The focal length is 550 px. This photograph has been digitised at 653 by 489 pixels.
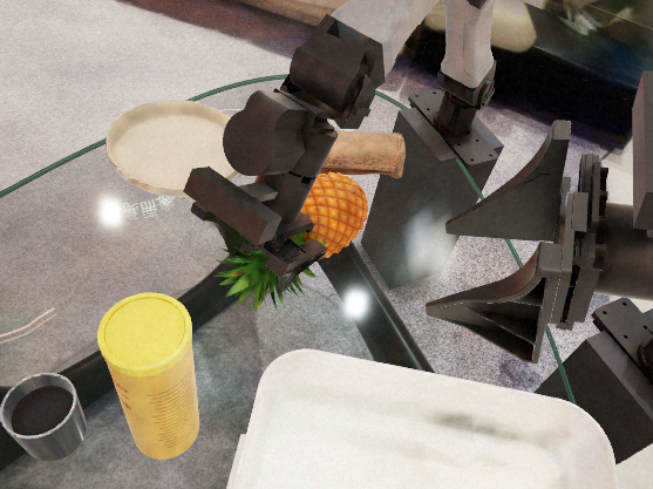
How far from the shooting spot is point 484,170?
997mm

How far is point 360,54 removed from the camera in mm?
503

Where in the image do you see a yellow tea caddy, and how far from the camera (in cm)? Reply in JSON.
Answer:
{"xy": [143, 360], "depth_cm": 41.0}

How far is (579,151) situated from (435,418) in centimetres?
127.5

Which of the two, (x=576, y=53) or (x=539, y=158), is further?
(x=576, y=53)

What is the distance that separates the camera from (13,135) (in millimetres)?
1343

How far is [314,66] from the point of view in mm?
508

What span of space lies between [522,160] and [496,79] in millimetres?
313

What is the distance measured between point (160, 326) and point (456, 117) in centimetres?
66.5

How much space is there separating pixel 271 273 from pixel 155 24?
136.3cm

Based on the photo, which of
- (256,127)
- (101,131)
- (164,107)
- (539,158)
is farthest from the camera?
(101,131)

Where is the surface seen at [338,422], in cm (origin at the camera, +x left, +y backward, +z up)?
(-1.3, -60.1, -19.4)

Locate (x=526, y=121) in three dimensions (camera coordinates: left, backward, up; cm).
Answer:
(-61.8, -167.8, 38.0)

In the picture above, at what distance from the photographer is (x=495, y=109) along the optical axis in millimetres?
1694

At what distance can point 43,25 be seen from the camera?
1.644 m

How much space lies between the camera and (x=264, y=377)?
1.774ft

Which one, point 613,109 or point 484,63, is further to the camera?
point 613,109

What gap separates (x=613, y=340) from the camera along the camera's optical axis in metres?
0.726
